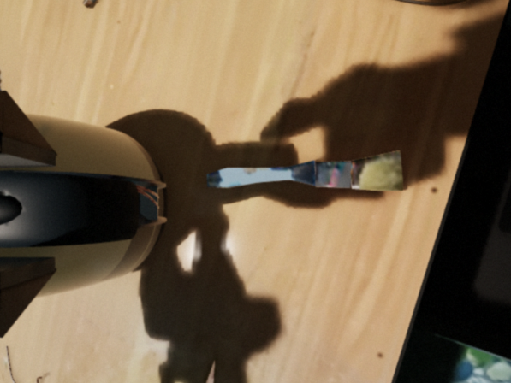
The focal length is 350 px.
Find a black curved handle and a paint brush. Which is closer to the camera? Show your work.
Black curved handle: at (98, 210), depth ≈ 16.2 cm
Paint brush: at (386, 174), depth ≈ 26.2 cm
Comparison: 16.2 < 26.2
Answer: black curved handle
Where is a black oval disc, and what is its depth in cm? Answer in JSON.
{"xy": [5, 210], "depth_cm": 14.5}
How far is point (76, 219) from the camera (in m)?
0.154
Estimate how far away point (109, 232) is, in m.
0.168
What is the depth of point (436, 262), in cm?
62.6
